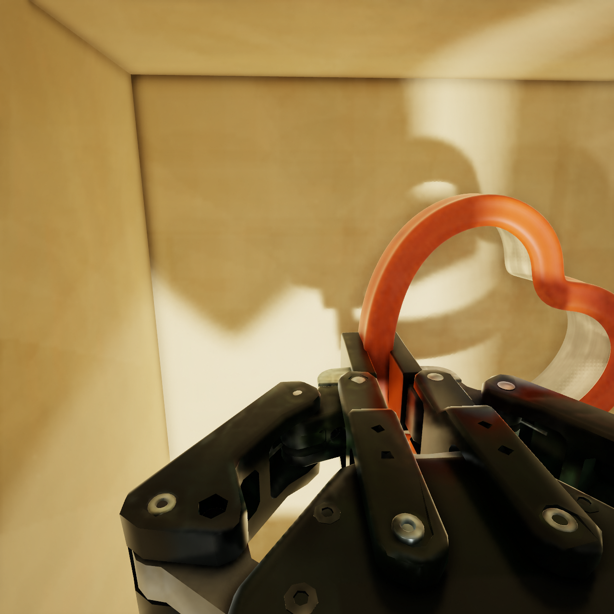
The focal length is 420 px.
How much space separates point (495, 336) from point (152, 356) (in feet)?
0.580

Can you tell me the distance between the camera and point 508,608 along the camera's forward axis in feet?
0.201

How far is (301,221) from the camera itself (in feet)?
0.656

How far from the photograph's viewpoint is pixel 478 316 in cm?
21.7

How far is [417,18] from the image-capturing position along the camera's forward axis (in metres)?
0.121

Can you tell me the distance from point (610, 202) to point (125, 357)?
0.237 m

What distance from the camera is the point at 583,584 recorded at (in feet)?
0.213

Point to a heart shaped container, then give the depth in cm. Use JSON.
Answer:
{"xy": [530, 238], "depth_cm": 13.8}

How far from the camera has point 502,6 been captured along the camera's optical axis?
0.113m

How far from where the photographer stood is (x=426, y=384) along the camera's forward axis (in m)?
0.119

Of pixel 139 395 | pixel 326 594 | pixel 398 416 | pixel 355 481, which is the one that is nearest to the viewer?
pixel 326 594

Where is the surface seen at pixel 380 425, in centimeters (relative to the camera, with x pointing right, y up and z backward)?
(1.6, -2.7, -9.4)

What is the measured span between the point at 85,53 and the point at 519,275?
179mm

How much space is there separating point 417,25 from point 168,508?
145 mm

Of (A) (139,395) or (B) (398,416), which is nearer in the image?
(B) (398,416)

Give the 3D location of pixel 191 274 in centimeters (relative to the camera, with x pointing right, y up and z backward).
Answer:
(-5.7, 1.6, -20.5)

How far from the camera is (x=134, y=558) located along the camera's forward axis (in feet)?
0.257

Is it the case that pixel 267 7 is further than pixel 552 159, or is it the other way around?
pixel 552 159
